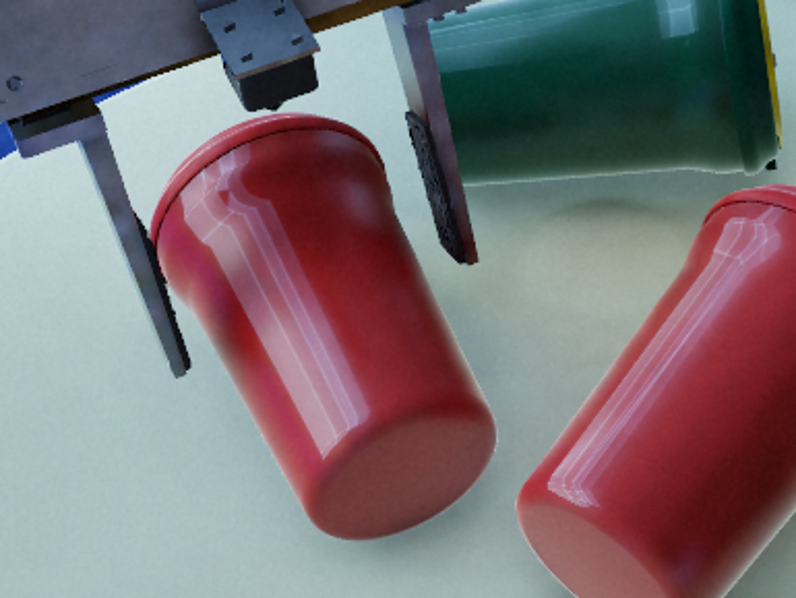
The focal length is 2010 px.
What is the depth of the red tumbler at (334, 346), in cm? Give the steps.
Actual size ≈ 14.0 cm
Edges: (236, 149), (423, 523)
Size in pixels = sqrt((423 - 236)^2 + (523 - 149)^2) = 418 px
Distance from the camera = focal length * actual size / size in pixels = 2010 * 14.0 / 418 = 67.3 cm
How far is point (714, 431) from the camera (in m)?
0.597
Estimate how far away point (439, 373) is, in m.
0.633
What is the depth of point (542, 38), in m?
0.747
